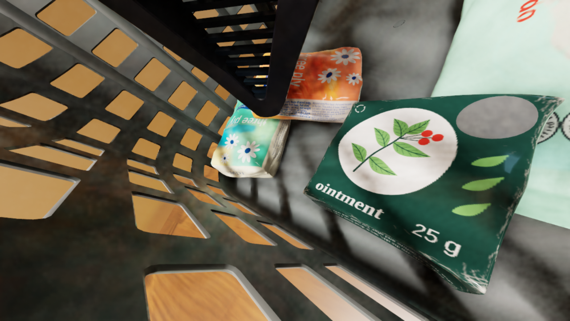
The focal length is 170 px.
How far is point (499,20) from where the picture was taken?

Roughly 6.5cm.

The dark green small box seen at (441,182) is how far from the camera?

Roughly 5.2cm.

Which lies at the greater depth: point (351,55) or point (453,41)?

Point (351,55).

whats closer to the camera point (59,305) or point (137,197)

Point (59,305).

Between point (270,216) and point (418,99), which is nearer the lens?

Point (418,99).

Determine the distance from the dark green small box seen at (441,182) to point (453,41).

Roughly 7.7cm.

